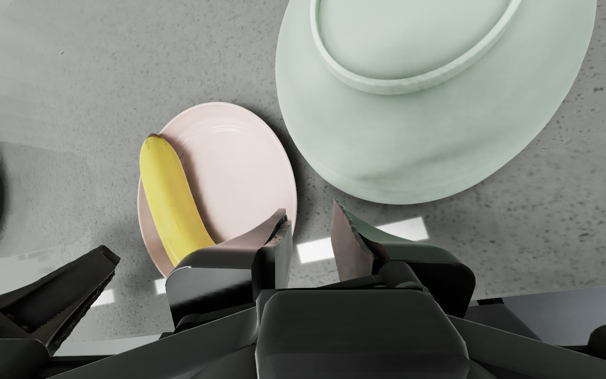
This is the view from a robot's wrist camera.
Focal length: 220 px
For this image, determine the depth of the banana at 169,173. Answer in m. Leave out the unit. 0.219
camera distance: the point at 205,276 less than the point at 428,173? Yes
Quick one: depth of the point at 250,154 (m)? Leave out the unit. 0.224
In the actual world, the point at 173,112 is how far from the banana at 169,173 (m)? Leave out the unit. 0.093
